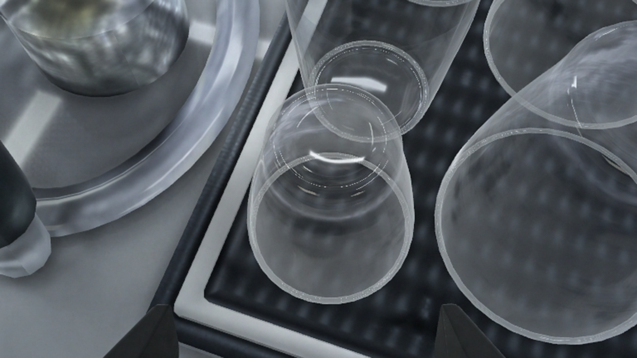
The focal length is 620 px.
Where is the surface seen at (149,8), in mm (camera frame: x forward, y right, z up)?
(207, -57, 57)

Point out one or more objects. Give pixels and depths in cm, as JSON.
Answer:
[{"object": "glass siphon coffee maker", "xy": [103, 191], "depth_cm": 20.7}]

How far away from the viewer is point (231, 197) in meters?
0.20

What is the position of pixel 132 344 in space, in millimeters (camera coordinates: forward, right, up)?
(103, -31, -28)

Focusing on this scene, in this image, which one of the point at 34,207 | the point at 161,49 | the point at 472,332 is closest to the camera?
the point at 472,332

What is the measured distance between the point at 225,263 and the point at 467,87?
10.7 cm

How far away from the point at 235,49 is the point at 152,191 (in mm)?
64

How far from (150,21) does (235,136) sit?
0.159 feet

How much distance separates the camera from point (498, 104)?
0.724 feet

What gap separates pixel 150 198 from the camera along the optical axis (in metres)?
0.21

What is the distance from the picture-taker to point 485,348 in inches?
4.00

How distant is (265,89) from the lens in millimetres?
224

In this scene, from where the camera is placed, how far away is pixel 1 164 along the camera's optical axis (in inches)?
6.24

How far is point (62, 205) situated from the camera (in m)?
0.20

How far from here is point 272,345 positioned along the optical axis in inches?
7.23

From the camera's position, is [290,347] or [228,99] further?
[228,99]

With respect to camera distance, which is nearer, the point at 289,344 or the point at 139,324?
the point at 139,324

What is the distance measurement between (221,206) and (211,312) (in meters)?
0.04
